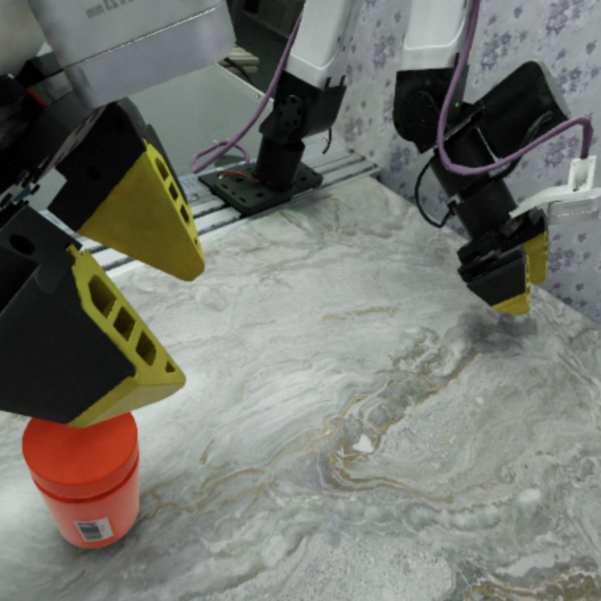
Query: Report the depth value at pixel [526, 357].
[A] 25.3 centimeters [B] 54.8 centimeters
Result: [B]
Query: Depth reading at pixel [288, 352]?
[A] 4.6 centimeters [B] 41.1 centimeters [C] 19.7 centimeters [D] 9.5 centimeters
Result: [B]
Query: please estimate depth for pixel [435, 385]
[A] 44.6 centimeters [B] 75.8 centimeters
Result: [A]
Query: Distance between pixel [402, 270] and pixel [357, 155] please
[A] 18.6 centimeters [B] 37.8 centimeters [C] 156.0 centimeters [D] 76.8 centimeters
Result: [B]
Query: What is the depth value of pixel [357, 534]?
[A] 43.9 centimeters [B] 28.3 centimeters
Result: [B]
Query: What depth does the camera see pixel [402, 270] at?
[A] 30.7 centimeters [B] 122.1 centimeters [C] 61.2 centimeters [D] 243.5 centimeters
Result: [C]
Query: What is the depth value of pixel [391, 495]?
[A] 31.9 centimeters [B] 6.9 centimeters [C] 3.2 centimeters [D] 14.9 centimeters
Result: [A]
